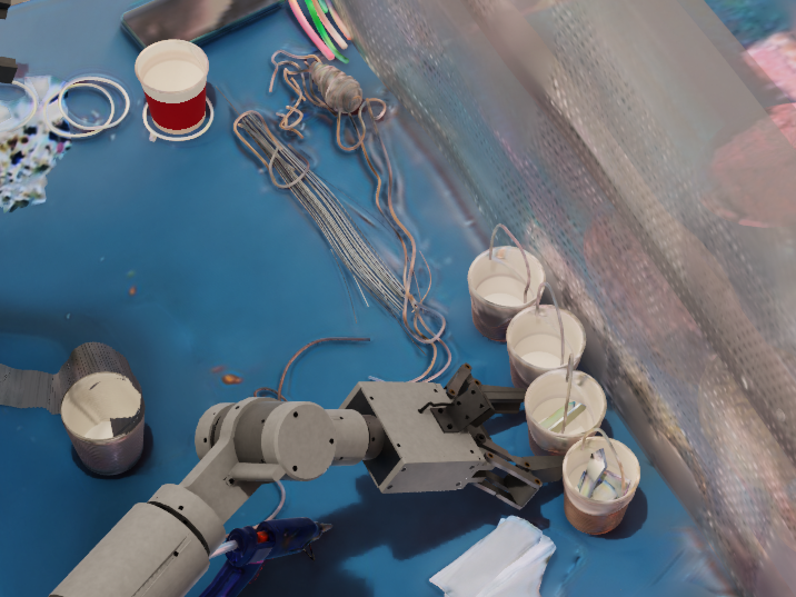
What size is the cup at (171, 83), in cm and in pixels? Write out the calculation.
Actual size ≈ 9.4 cm
Edges: (171, 40), (171, 133)
Size in the image = 133 - 40 = 93 px
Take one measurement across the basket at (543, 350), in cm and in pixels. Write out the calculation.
Actual size ≈ 7.3 cm
Edges: (507, 349), (576, 317)
Size in the image = sqrt((576 - 507)^2 + (349 - 317)^2) = 76 px
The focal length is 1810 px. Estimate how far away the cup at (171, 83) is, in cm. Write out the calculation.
Depth = focal length * actual size / size in the image = 1810 * 9.4 / 93 = 182.9 cm
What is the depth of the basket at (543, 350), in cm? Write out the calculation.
Depth = focal length * actual size / size in the image = 1810 * 7.3 / 76 = 173.9 cm
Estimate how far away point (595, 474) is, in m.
1.634
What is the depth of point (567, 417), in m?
1.677
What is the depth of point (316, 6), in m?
1.973
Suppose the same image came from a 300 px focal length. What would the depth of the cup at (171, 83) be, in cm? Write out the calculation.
Depth = focal length * actual size / size in the image = 300 * 9.4 / 93 = 30.3 cm
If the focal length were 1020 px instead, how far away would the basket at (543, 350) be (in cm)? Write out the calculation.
Depth = focal length * actual size / size in the image = 1020 * 7.3 / 76 = 98.0 cm
